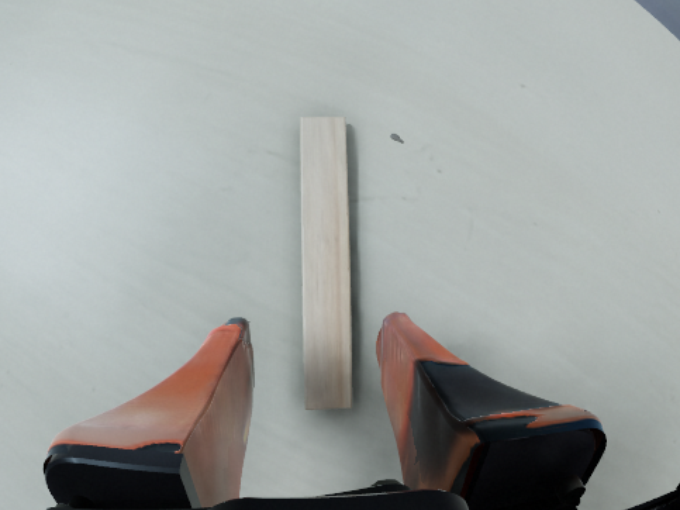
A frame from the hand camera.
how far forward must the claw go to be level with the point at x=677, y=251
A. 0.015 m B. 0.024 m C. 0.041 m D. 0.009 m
C
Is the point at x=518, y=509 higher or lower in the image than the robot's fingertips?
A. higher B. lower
B
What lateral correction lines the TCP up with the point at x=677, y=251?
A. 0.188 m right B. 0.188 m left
A
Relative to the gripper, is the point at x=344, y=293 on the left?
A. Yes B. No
B
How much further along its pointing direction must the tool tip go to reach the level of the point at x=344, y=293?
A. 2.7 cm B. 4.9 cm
A
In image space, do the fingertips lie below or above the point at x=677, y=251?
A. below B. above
A
